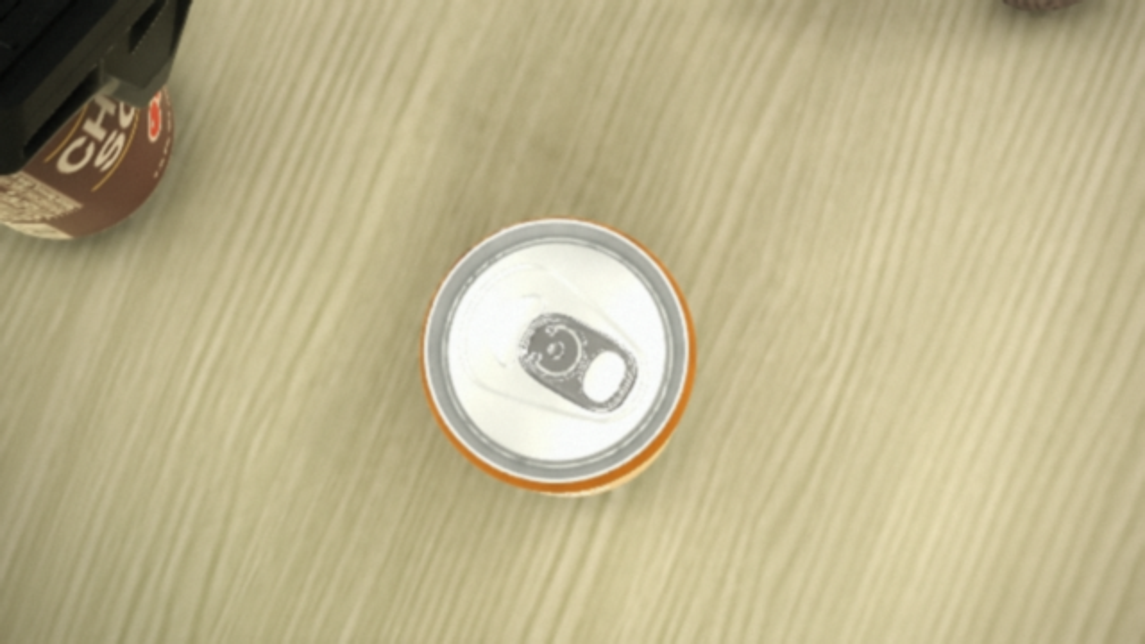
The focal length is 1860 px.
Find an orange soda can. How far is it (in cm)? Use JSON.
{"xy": [528, 358], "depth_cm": 37.8}
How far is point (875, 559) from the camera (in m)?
0.475
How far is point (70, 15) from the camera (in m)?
0.320
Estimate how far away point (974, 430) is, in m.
0.477
